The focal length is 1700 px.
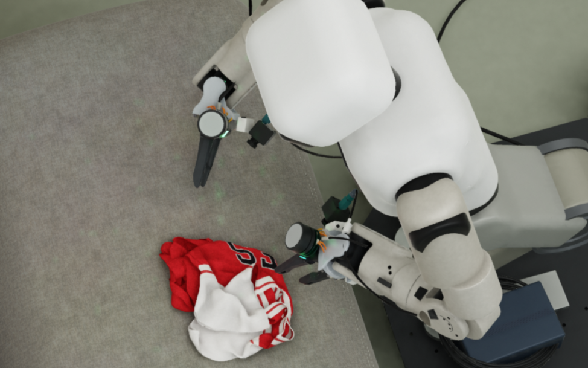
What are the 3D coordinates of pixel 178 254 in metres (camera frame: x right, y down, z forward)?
(-0.178, 0.108, 2.626)

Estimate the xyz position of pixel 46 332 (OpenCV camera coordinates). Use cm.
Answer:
(-38.1, 22.8, 262.1)

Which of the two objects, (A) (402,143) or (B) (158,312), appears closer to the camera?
(A) (402,143)

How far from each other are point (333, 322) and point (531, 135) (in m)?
0.615

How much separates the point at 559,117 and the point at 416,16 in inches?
39.29

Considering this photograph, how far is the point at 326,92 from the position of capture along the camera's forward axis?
6.696ft

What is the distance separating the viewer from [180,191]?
269.5 centimetres

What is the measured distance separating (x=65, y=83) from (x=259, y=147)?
33.5 centimetres

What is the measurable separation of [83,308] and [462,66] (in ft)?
3.259

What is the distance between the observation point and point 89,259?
8.697 feet

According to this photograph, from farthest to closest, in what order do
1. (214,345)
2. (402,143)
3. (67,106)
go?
(67,106)
(214,345)
(402,143)

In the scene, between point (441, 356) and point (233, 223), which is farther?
point (441, 356)

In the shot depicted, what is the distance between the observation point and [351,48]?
204.7 cm

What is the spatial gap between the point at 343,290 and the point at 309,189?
185 millimetres

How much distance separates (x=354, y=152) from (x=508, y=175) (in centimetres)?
48.1

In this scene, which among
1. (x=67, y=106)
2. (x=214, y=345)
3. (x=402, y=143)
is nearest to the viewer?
(x=402, y=143)

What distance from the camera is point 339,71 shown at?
2.032 m

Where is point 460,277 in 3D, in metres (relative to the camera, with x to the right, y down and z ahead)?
(0.218, 0.122, 2.234)

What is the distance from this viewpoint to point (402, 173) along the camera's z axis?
218.7 cm

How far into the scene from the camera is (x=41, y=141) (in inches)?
107.93

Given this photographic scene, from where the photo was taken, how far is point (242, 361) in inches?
101.30

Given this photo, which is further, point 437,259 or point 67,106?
point 67,106

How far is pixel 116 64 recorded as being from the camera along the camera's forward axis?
9.161ft
